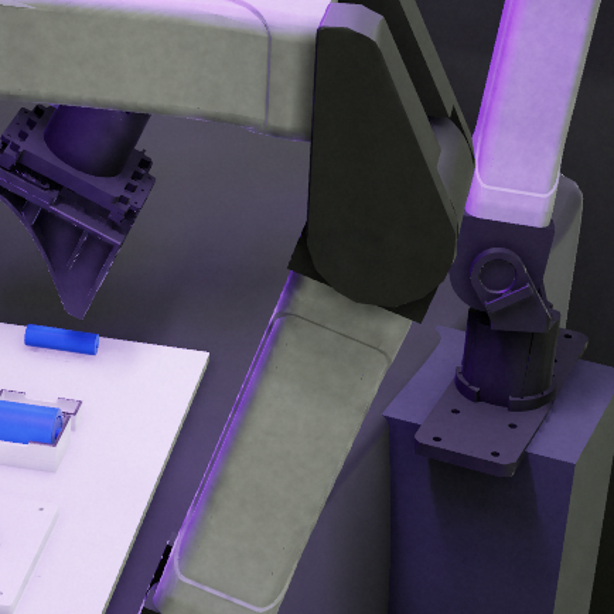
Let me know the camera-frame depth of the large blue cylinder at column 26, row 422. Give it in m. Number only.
1.44
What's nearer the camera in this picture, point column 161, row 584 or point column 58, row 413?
point column 161, row 584
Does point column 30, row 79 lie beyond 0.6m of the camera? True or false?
True.
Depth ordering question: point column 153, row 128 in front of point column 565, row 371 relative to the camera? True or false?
False.
